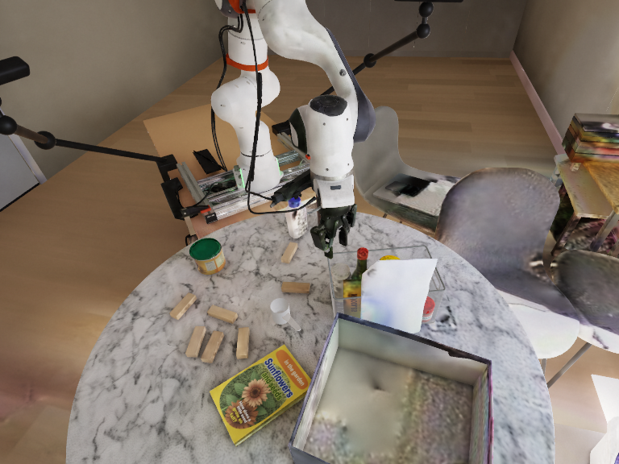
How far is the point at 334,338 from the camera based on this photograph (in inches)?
30.31

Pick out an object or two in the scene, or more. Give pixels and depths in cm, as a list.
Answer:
- chair [595,289]: 125.3 cm
- wooden block [214,337]: 85.7 cm
- yellow book [263,403]: 73.3 cm

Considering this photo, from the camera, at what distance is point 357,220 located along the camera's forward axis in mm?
1177

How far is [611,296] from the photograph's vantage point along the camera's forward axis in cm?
123.1

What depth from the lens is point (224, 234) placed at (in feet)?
3.821

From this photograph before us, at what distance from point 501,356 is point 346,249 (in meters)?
0.481

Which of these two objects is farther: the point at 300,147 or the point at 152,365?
the point at 152,365

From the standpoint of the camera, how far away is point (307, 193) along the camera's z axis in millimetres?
1354

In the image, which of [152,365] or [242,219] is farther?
[242,219]

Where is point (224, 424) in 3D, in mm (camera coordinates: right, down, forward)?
(-172, 389, 722)

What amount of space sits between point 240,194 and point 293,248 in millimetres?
401

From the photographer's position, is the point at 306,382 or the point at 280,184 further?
the point at 280,184

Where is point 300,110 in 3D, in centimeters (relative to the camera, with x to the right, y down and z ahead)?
(-1.9, -24.3, 71.6)

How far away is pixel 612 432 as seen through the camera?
1140mm

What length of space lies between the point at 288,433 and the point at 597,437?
1308mm

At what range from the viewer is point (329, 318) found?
896 mm

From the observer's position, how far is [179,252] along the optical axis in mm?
1111

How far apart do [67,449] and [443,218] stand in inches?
49.29
